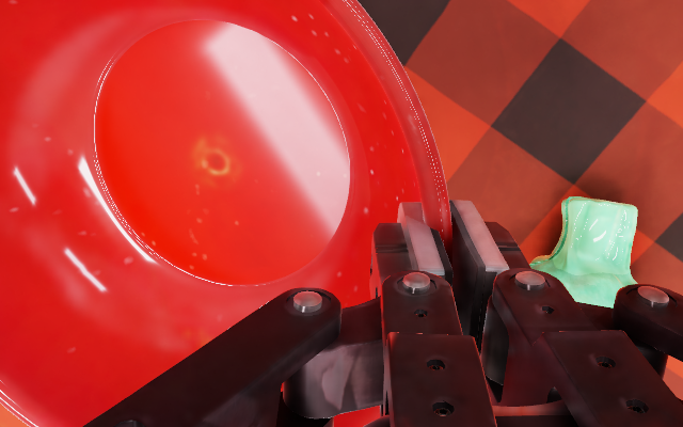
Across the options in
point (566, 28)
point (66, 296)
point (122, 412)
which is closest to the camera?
point (122, 412)

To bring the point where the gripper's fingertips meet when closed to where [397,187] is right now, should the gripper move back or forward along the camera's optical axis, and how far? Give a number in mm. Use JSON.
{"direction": "forward", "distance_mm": 21}

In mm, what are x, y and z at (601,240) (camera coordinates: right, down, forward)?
(94, 10, 257)

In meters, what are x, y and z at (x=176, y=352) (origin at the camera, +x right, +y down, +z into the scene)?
(-0.054, 0.046, 0.234)

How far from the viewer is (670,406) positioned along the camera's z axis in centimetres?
8.8

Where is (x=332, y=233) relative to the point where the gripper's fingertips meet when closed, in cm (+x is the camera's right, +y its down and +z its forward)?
(-2.4, -0.1, 4.8)

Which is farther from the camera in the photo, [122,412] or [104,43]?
[104,43]

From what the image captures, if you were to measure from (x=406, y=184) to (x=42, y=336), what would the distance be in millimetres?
127

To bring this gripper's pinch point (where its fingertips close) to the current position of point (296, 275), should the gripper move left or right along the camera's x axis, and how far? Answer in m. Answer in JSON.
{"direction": "left", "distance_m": 0.036}

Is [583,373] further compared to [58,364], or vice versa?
[58,364]

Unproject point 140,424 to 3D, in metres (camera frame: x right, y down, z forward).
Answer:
(-0.026, 0.027, 0.091)

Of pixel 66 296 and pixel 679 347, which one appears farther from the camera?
pixel 66 296

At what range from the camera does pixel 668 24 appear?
249 millimetres

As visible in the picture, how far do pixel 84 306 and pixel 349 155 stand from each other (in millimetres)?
103

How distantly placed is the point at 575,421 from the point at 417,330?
2.8cm

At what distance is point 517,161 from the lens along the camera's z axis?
0.278 m

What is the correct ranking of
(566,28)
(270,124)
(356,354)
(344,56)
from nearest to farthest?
1. (356,354)
2. (344,56)
3. (270,124)
4. (566,28)

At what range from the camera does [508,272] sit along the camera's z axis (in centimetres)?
12.9

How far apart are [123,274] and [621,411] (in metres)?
0.189

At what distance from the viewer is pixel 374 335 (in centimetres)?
11.9

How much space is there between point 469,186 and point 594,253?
56 mm

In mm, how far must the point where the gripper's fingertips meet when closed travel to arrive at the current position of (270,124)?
67

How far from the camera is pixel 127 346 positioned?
0.234 meters

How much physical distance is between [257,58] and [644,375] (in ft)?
0.473

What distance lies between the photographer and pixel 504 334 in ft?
0.409

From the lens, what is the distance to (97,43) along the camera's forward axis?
8.45 inches

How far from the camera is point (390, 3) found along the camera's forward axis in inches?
10.32
